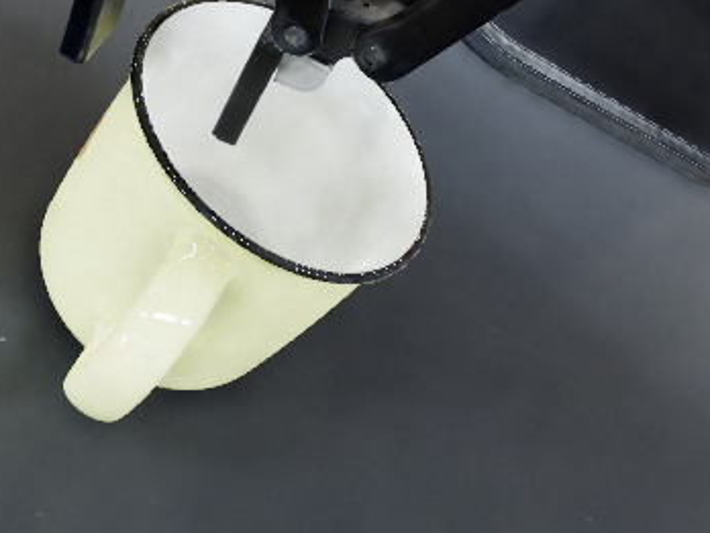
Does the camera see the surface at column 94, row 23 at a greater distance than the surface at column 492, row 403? No.
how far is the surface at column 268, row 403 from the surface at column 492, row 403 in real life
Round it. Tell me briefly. Around 11 centimeters, point to point.
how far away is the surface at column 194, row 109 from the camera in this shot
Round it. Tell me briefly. The surface at column 194, row 109 sits about 30 centimeters away.
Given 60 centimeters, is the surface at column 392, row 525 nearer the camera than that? Yes.
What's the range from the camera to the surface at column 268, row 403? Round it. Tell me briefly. Approximately 32 centimeters.
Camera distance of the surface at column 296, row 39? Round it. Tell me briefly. That's 21 centimeters.
